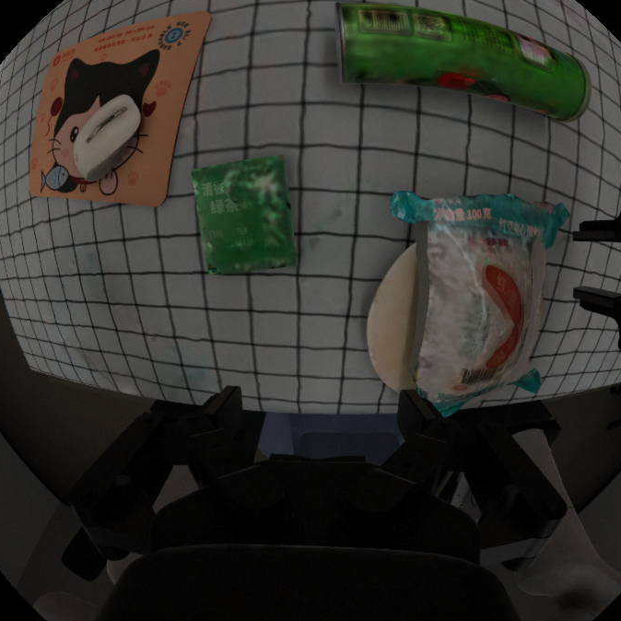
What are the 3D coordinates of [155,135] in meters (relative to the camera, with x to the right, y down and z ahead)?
(-0.146, -0.163, 0.200)

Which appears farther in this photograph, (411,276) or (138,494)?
(411,276)

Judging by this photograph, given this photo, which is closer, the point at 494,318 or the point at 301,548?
the point at 301,548

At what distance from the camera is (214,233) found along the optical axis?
0.778 ft

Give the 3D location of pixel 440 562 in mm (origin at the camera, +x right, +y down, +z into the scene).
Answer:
(16, 31, 22)

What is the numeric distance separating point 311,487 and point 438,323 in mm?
184

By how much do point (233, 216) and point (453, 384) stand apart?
0.244 meters

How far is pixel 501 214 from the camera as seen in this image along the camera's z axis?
0.176m

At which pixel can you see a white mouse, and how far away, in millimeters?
[103, 138], 176 millimeters

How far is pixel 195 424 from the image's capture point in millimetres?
96

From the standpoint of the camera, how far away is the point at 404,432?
0.415ft

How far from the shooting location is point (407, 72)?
0.438 ft

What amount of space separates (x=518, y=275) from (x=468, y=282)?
0.051 m

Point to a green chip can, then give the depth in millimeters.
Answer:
[498, 69], 110 millimeters

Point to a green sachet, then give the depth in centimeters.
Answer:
[263,213], 22.6 centimeters

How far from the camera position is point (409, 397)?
0.126 m

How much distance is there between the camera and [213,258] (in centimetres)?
24.8

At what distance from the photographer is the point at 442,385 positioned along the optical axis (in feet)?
0.754

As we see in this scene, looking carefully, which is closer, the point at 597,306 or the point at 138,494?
the point at 138,494

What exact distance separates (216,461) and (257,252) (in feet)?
0.647
